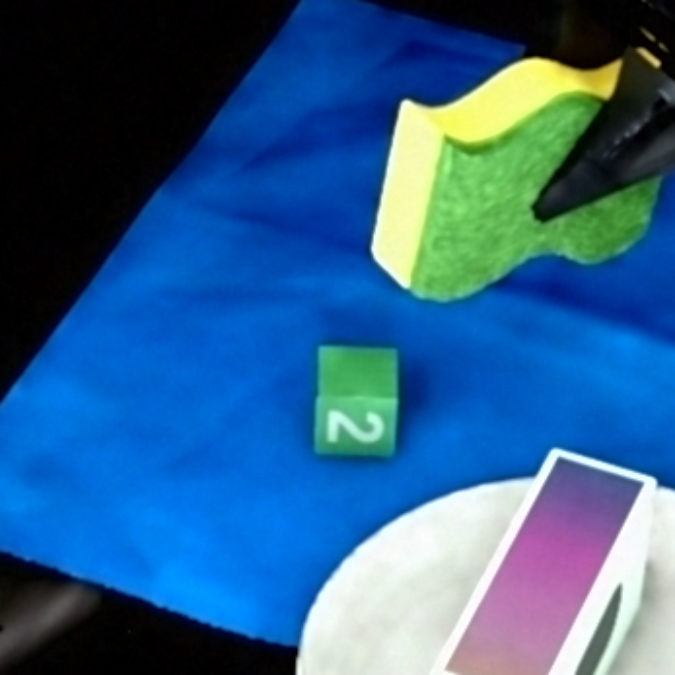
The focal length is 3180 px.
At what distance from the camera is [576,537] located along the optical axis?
1.078 meters

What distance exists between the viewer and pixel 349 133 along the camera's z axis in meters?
1.359

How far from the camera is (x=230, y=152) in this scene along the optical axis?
1.348m

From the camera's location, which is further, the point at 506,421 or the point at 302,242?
the point at 302,242

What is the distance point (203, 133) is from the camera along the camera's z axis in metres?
1.361

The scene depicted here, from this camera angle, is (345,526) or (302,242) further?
(302,242)

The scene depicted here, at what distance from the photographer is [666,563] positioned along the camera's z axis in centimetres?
115.5

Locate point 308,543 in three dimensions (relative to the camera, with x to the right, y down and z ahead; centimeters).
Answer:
(-1.1, 7.6, 116.9)

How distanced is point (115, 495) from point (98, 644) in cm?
7.5

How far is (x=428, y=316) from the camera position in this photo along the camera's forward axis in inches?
49.94

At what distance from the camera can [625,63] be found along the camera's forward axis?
107.5 centimetres

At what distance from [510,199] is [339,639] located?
166 mm

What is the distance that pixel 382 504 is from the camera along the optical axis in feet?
3.889

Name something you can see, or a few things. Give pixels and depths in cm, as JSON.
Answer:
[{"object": "green cube", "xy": [343, 428], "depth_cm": 119.5}, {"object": "yellow green sponge", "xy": [428, 240], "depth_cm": 108.0}]

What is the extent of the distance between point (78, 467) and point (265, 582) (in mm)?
93

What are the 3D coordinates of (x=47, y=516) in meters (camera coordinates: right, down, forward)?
(-0.107, 0.066, 1.176)

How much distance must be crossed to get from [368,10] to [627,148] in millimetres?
355
